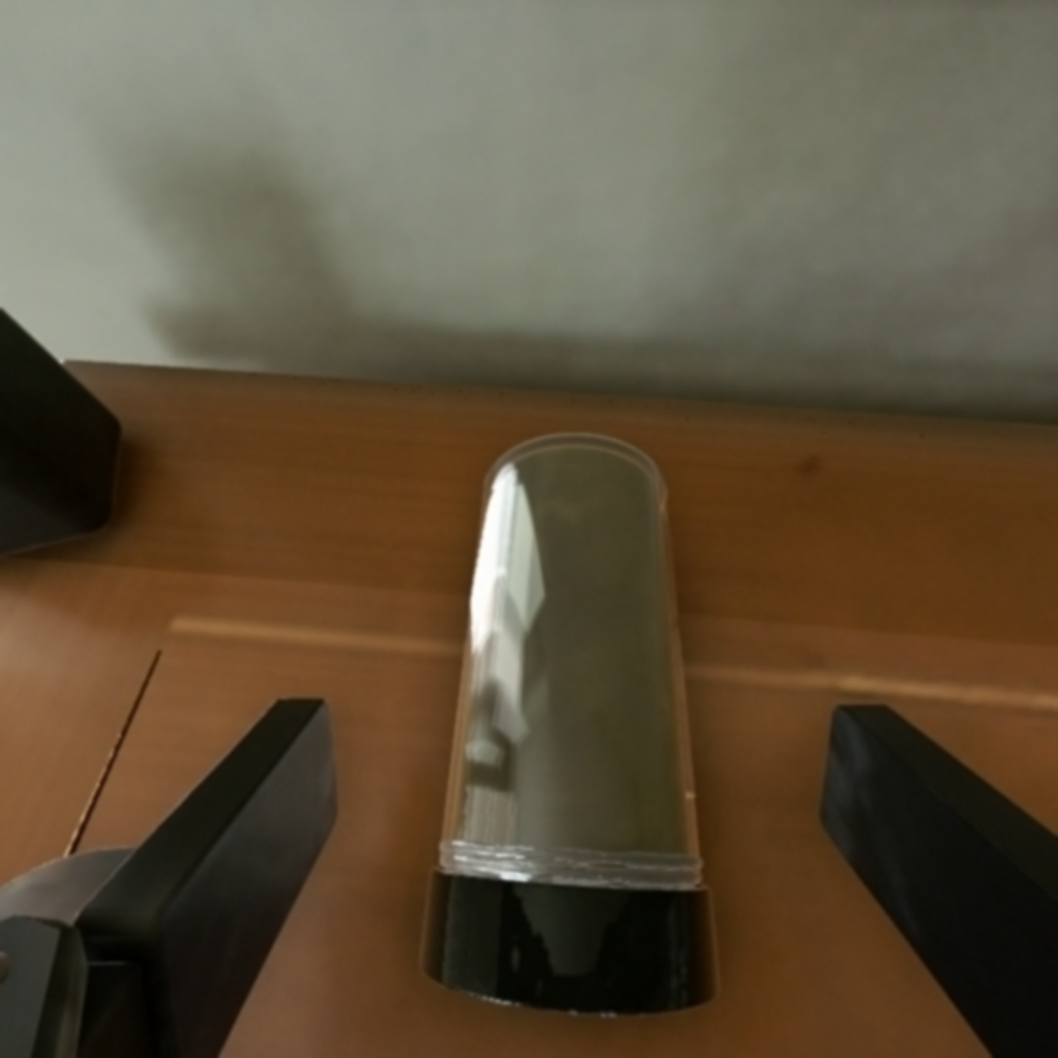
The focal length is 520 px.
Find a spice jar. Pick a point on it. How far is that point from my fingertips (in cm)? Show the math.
Where the fingertips would meet: at (574, 727), depth ≈ 8.9 cm
Spice jar: at (584, 561), depth ≈ 9.2 cm
Forward = object depth - fingertip depth = 9.2 - 8.9 = 0.3 cm
Right of the fingertips ≈ 0.2 cm
Down from the fingertips ≈ -2.8 cm
Total distance = √(forward² + right² + down²) = √(0.3² + 0.2² + (-2.8)²) = 2.8 cm
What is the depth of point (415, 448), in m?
0.159
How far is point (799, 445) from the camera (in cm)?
16.0
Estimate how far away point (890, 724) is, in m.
0.070
